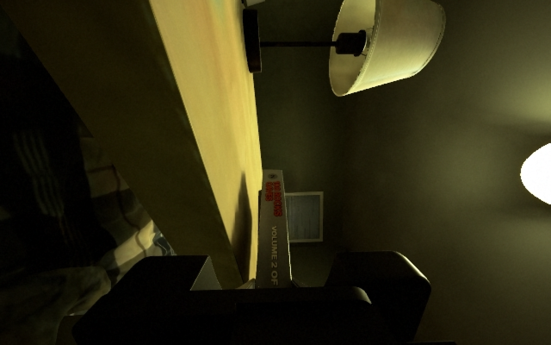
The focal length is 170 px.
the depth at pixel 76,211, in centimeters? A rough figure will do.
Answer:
Close to 39 centimeters.
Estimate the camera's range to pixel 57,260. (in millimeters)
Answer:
The camera is 331 millimeters from pixel 57,260.
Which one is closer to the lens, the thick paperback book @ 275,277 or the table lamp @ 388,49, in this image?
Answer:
Going with the thick paperback book.
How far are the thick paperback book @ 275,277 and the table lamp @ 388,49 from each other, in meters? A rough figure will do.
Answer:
Straight line: 0.44 meters.
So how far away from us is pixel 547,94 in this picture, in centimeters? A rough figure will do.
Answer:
That's 81 centimeters.
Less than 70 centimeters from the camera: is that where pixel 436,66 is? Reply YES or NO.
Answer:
NO
